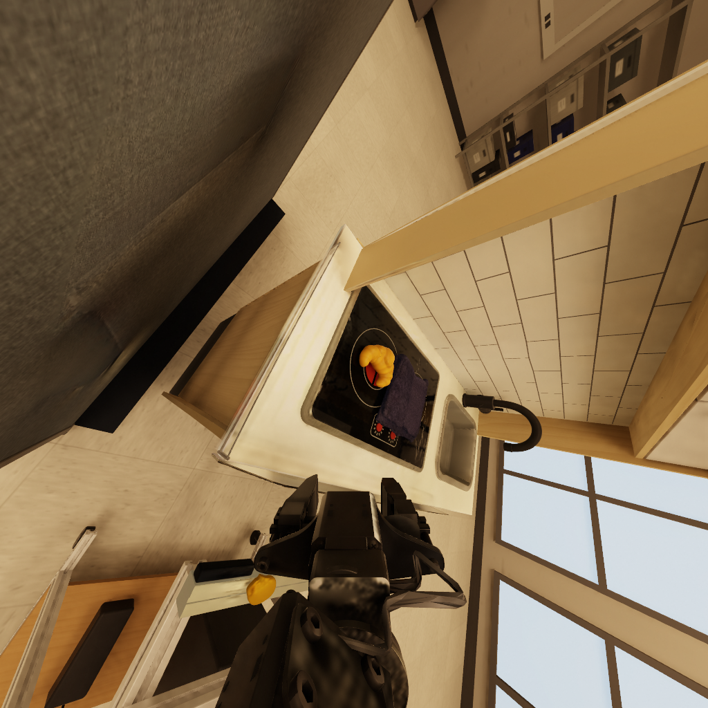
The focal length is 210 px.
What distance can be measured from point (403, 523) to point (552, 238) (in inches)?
10.87

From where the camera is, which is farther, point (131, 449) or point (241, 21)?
point (131, 449)

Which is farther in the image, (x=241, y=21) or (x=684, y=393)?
(x=684, y=393)

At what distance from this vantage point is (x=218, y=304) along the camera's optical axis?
29.69 inches

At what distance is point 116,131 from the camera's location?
0.116 metres

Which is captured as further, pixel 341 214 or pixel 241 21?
pixel 341 214

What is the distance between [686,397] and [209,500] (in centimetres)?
106.9

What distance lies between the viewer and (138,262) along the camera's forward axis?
0.791 ft

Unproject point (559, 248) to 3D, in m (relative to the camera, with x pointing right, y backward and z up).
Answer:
(0.203, -0.207, 0.104)

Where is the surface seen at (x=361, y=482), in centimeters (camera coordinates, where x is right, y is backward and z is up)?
(1.0, -25.8, -15.8)

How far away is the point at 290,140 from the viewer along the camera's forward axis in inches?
18.99

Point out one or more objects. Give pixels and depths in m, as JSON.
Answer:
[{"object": "purple cloth", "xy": [394, 406], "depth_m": 0.285}, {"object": "yellow croissant", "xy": [379, 362], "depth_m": 0.263}]

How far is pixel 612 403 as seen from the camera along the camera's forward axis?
0.393 metres

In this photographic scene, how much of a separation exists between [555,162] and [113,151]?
28.3 centimetres

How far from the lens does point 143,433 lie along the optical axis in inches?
23.66

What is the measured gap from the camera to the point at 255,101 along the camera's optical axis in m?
0.227

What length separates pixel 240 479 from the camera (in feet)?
2.532

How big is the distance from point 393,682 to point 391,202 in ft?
6.707
